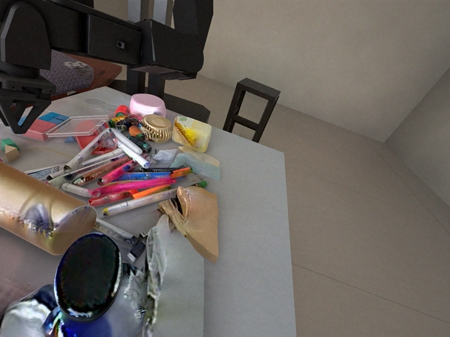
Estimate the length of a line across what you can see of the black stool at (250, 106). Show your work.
Real size ≈ 28.9 cm
Edge pixels: (243, 125), (260, 83)
Size in the image = √((260 - 243)² + (125 - 83)²) = 45 px
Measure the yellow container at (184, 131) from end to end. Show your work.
Real size ≈ 9.9 cm
Edge pixels: (172, 127), (209, 139)
Size in the image = √((209 - 172)² + (139 - 127)²) = 39 px
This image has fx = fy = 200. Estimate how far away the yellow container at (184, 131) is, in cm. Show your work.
Depth = focal length · real size / size in the image = 200 · 9.9 / 39 = 50.8 cm
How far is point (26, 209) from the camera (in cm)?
23.2
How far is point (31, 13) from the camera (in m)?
0.28
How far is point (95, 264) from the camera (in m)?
0.20
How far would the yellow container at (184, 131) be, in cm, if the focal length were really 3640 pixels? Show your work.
Depth = focal length · real size / size in the image = 3640 · 9.9 / 39 = 924.0 cm
